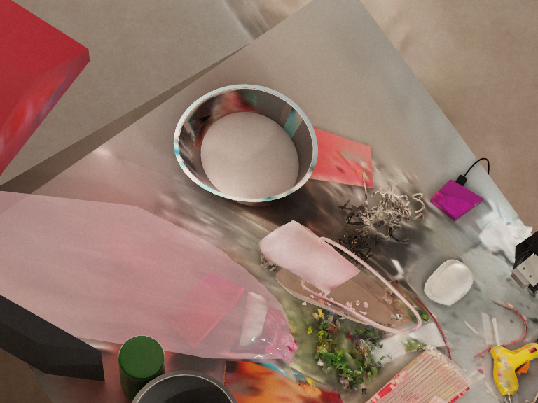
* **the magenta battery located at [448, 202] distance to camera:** 4.5 m
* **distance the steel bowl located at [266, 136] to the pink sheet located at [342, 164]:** 0.2 m
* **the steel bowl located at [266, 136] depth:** 4.5 m
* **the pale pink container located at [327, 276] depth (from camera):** 4.3 m
